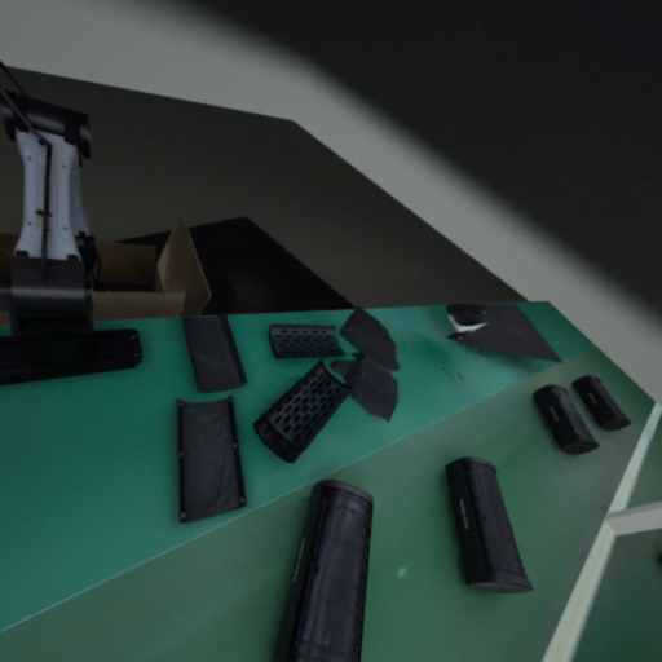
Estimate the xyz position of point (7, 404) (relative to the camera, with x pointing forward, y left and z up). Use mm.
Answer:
(402, 442, -100)

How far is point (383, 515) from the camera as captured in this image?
1.775ft

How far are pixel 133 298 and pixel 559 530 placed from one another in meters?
1.175

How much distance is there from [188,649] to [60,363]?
1.318 feet

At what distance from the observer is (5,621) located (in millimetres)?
295

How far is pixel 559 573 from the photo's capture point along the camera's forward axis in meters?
0.634

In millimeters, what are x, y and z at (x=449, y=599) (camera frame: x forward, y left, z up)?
(499, -200, -454)

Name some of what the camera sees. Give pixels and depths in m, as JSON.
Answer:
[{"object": "assembled black speaker", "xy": [484, 548], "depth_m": 0.510}, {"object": "dark grey plain shell", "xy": [223, 360], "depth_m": 0.591}]

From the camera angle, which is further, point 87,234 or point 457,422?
point 457,422

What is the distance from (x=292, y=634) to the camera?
0.335 metres

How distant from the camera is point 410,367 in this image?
862 mm

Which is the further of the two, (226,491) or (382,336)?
(382,336)

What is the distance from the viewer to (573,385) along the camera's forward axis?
4.220ft

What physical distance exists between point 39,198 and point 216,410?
1.271 feet

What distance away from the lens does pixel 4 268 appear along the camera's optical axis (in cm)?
89.8

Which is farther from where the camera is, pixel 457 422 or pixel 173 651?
pixel 457 422

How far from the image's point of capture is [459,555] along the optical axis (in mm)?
558

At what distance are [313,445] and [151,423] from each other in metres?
0.279
